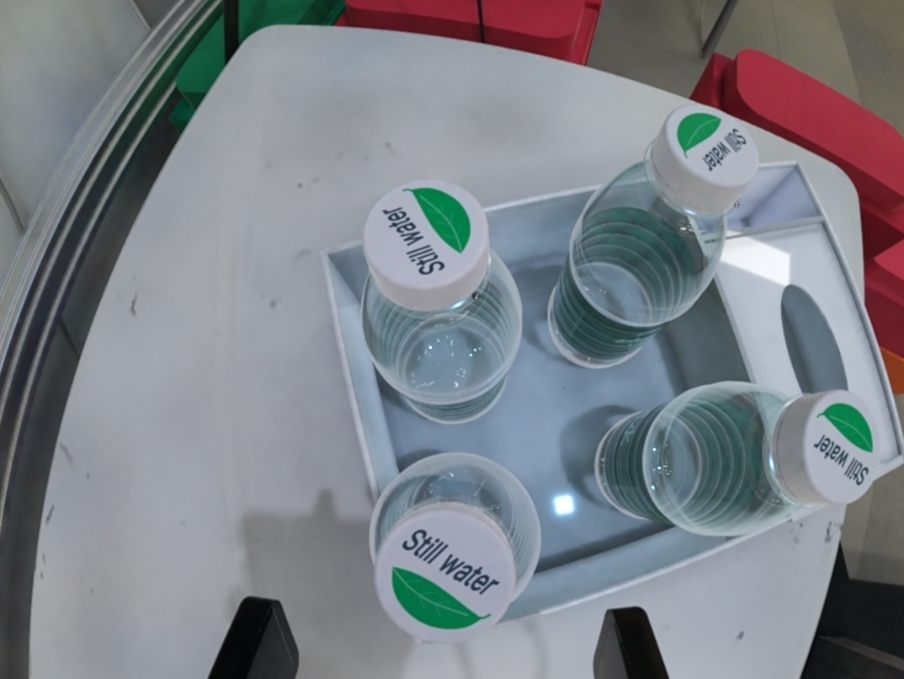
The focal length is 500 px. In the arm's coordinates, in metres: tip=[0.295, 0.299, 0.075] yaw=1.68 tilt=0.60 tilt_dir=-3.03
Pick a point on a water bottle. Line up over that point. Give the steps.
Water bottle: pixel (725, 448)
Going straight down, the gripper lands at: (446, 611)
Error right in the picture ≈ 0.087 m
Error up in the picture ≈ 0.037 m
Picture right, in the arm's axes = (cos(yaw), sin(yaw)) = (cos(1.68), sin(1.68)) = (-0.109, 0.994)
Picture up, in the arm's axes = (-sin(yaw), cos(yaw)) = (-0.994, -0.109)
Move = error right × picture right + error up × picture up = 0.087 × (-0.109, 0.994) + 0.037 × (-0.994, -0.109) = (-0.046, 0.082) m
Goal = tip + move = (0.295, 0.299) + (-0.046, 0.082) = (0.249, 0.381) m
Distance to move = √((-0.046)² + 0.082²) = 0.094 m
Lined up to begin with (within 0.02 m)? 0.094 ≥ 0.02, so no
